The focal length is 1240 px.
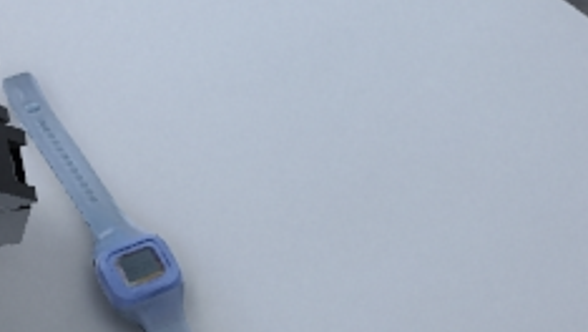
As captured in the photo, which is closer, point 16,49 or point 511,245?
point 511,245

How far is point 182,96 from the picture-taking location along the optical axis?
63.6 cm

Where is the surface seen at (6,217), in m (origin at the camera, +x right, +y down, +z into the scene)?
(-0.108, 0.019, 0.470)

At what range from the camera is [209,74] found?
2.130ft

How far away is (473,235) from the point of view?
0.60 metres

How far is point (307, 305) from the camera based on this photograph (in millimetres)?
561

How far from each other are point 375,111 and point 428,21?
3.18 inches

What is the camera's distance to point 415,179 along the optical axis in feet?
2.03

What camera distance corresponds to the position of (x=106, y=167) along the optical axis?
600 mm

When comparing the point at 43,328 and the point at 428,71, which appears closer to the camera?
the point at 43,328

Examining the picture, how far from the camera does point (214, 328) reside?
54.8cm

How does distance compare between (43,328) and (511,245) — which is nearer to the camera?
(43,328)

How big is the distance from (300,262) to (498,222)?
10.4cm

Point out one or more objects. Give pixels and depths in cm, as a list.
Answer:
- blue watch (147, 298): 54.2 cm

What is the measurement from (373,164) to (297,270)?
3.09 inches

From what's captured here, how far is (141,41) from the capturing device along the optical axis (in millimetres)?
659

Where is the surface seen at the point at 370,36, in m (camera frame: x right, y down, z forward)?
(0.042, -0.071, 0.683)

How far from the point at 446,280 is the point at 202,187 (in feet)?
0.41
